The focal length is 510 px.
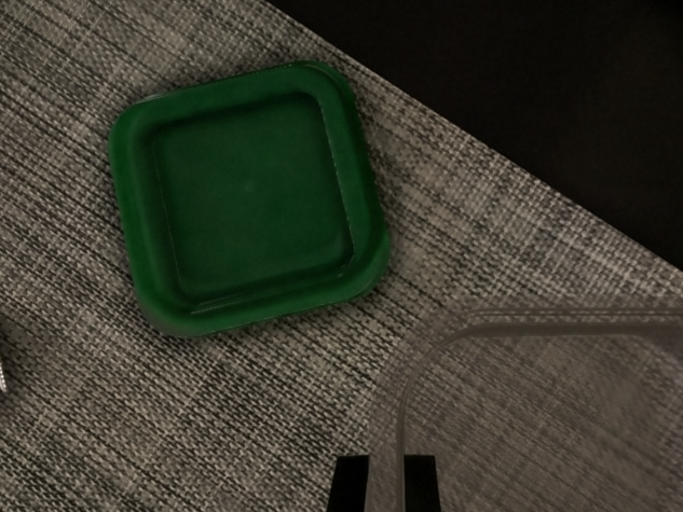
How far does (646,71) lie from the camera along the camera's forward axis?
172 mm

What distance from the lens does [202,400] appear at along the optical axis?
18.8 centimetres

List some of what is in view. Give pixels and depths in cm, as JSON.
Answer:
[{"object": "green square lid", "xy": [192, 195], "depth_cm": 18.6}]

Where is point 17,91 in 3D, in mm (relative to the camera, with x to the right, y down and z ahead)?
(-117, -62, 197)

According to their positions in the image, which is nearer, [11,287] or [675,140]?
[675,140]

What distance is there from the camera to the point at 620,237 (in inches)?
6.69

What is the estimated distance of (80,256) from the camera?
0.637 feet

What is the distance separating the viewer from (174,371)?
18.9 centimetres

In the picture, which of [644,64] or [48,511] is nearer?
[644,64]

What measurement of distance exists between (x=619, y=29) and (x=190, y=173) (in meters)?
0.167

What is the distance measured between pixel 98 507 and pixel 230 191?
4.57 inches

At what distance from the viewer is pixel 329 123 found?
177mm

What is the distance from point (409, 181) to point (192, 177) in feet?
0.253

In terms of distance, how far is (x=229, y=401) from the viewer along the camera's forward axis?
187 millimetres

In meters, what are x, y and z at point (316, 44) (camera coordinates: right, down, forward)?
(-0.009, -0.079, 0.186)

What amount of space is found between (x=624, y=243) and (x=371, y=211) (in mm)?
90

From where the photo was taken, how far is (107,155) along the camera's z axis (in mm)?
193
